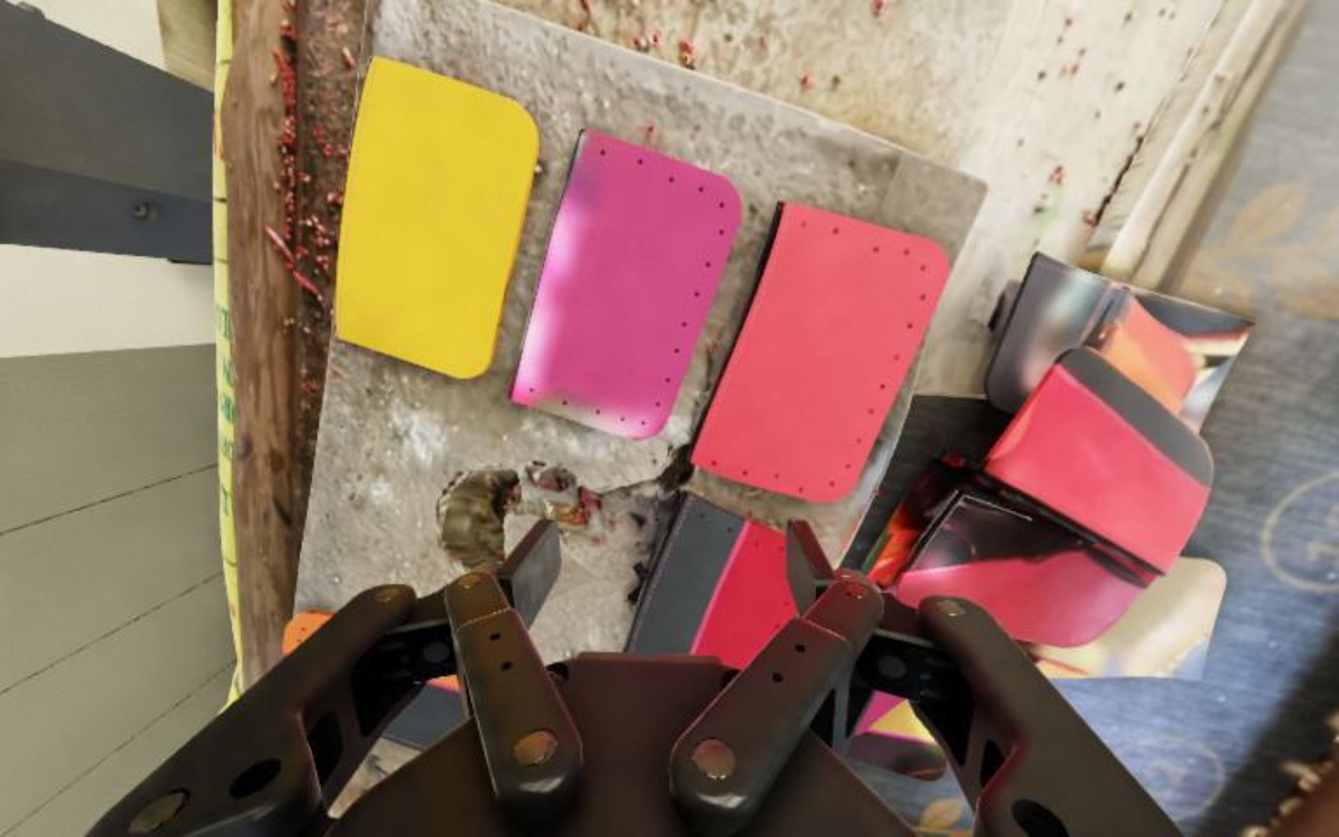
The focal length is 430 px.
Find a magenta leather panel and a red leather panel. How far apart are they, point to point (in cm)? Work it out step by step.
Magenta leather panel: at (614, 374), depth ≈ 18.8 cm
Red leather panel: at (787, 394), depth ≈ 18.0 cm
Offset in the image plane ≈ 7.3 cm
Depth offset = 18.8 − 18.0 = 0.8 cm
Total distance = √(offset in the image plane² + depth offset²) = √(7.3² + 0.8²) = 7.3 cm
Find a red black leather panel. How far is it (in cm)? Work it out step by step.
Pixel: (1156, 483)
Edges: (1068, 528), (1149, 394)
Span in the image = √((1149 − 1068)² + (528 − 394)²) = 157 px
Physical span ≈ 7.1 cm
Depth = focal length × physical span ÷ span in the image = 430 × 7.1 ÷ 157 = 19.4 cm
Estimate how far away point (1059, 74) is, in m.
0.204
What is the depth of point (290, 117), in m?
0.203
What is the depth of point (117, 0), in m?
0.736
